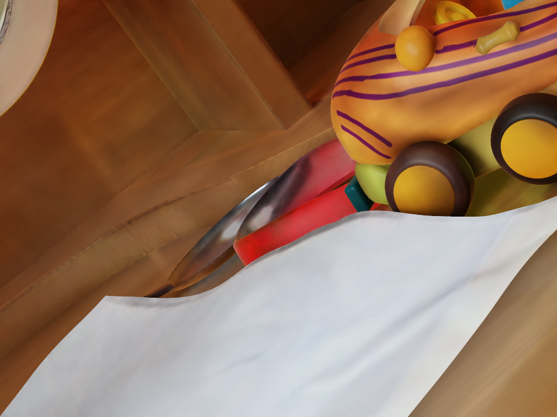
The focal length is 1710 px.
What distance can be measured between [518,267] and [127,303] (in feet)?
0.825

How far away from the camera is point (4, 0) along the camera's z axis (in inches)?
25.00

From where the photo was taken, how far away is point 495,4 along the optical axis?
0.569 metres

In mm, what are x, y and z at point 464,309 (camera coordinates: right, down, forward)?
(50, 27, 457)

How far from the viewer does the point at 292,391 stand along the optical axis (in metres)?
0.492

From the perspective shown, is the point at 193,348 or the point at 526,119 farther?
the point at 193,348

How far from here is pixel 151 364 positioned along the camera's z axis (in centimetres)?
60.3

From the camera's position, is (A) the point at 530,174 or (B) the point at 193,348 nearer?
(A) the point at 530,174

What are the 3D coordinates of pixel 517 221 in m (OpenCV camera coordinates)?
(0.069, 0.004, 0.493)

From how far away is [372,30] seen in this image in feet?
1.844

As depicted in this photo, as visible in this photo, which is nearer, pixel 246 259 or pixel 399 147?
pixel 399 147

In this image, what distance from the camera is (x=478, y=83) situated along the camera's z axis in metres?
0.525

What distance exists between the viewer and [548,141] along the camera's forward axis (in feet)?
1.666

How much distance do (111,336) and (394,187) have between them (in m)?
0.164

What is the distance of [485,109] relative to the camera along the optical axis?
529 millimetres

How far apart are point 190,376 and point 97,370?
0.098 m

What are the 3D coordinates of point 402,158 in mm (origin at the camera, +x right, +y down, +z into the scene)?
(39, -16, 538)

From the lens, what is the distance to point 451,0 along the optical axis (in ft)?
1.865

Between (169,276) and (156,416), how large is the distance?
160mm

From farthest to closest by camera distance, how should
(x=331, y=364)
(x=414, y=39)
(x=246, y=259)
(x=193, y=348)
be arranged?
1. (x=246, y=259)
2. (x=193, y=348)
3. (x=414, y=39)
4. (x=331, y=364)

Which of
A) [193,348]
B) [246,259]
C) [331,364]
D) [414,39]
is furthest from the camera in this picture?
[246,259]

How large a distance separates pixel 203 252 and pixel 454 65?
206mm

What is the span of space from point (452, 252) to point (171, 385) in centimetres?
11.1
